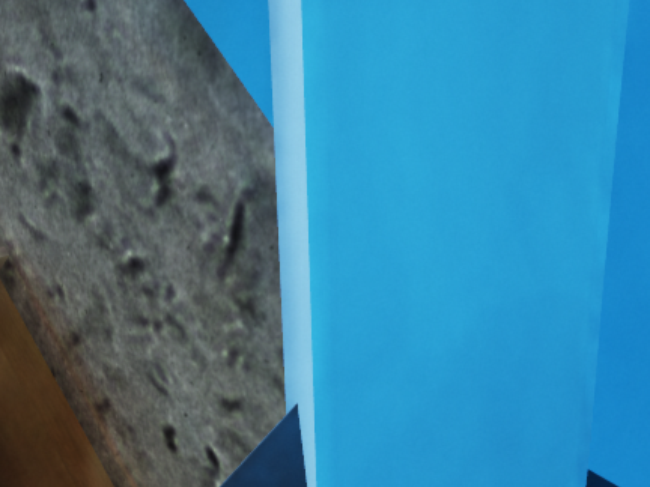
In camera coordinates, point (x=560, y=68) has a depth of 5.0 cm.
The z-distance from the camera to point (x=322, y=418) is 5.7 cm.
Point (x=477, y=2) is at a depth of 4.9 cm.
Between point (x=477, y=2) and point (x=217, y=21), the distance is 23.8 cm.
